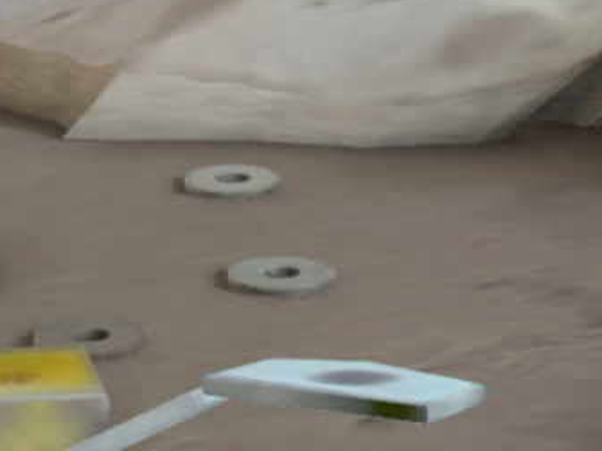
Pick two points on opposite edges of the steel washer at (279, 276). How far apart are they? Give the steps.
Real span ≈ 2.7 cm
Edges: (226, 276), (334, 276)
Span in pixels = 334 − 226 = 108 px
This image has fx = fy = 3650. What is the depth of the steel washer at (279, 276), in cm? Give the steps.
Depth = focal length × real span ÷ span in pixels = 3650 × 2.7 ÷ 108 = 91.2 cm
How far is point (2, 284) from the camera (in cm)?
91.6
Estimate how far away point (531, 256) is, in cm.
93.0
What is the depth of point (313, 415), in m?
0.820
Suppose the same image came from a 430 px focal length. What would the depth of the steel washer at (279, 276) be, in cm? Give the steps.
Depth = focal length × real span ÷ span in pixels = 430 × 2.7 ÷ 108 = 10.8 cm
